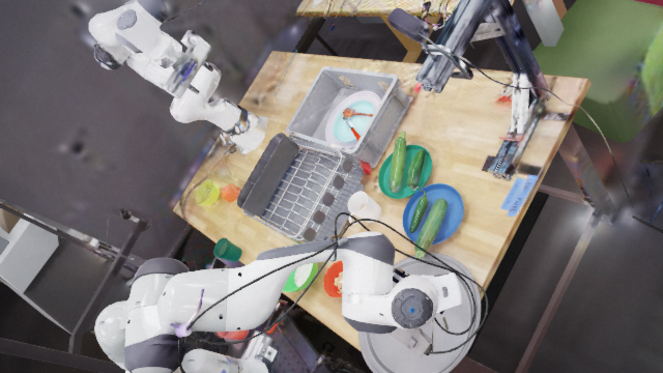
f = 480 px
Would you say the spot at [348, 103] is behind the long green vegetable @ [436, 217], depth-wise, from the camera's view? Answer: yes
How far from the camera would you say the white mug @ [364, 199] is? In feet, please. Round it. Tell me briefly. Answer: The white mug @ [364, 199] sits 5 ft from the camera.
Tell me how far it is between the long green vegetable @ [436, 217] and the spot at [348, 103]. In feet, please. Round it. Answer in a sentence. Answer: As the crow flies, the long green vegetable @ [436, 217] to the spot at [348, 103] is 2 ft.
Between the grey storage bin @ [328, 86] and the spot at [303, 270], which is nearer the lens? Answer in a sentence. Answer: For the spot at [303, 270] versus the grey storage bin @ [328, 86], closer to the camera is the spot at [303, 270].
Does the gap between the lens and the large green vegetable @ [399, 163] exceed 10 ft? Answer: no
